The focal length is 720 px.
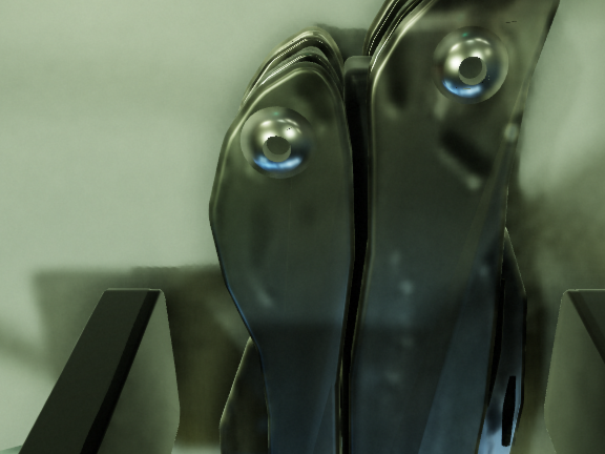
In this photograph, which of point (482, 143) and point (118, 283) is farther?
point (118, 283)

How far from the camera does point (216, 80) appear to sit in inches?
3.23

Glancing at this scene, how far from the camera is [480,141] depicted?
66mm

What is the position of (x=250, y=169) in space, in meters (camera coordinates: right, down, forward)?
(-0.005, -0.005, 0.068)

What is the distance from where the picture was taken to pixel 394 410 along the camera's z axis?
0.080 metres

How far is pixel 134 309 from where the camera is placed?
0.084 metres

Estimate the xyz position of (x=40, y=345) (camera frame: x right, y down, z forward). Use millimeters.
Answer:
(-36, 16, 100)

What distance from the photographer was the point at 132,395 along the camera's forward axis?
7.6 cm

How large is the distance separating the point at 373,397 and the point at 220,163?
32 millimetres

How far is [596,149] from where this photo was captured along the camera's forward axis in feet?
0.275

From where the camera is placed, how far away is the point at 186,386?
0.102 meters

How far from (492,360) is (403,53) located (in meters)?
0.035

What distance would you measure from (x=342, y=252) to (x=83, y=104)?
3.6cm

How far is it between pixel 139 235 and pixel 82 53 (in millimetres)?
23

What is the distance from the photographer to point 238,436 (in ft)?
0.325

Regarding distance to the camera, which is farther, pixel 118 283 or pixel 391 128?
pixel 118 283

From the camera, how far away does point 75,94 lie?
0.083 meters

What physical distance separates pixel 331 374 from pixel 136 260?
0.031 metres

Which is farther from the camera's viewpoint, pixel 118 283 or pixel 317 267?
pixel 118 283

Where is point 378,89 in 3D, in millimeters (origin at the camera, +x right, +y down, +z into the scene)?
(7, -12, 64)

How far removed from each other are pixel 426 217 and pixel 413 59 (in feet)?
0.050
